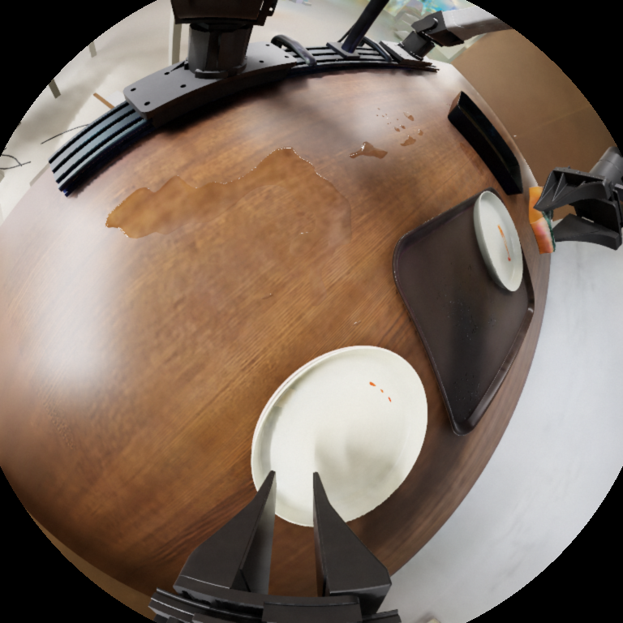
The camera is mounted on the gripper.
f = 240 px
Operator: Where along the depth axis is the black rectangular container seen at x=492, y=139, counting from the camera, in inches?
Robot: 16.0 inches
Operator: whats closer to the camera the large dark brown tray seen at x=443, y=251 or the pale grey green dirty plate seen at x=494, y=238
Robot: The large dark brown tray
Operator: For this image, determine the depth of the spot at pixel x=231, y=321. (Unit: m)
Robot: 0.184 metres
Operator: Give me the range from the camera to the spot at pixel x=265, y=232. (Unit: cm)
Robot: 19.7 centimetres
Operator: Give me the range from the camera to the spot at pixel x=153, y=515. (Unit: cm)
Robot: 13.8 centimetres
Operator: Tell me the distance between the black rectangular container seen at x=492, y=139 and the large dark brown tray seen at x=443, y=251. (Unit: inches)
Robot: 21.1 inches
